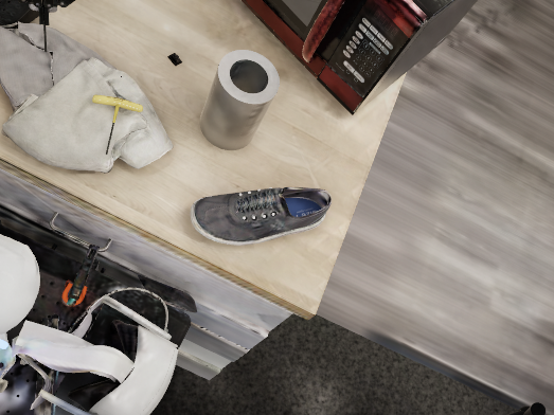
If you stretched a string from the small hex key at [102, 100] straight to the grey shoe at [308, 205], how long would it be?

Just about 38.4 cm.

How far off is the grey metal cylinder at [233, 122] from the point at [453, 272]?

About 140.6 cm, straight-line.

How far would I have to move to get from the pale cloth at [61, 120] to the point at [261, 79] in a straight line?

Estimated: 31.9 cm.

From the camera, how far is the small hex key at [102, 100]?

100.1 cm.

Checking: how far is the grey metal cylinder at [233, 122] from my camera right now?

That's 100.4 cm.

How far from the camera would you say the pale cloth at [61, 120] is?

Roughly 96.4 cm from the viewpoint.

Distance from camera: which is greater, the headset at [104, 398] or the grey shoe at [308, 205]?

That's the grey shoe.

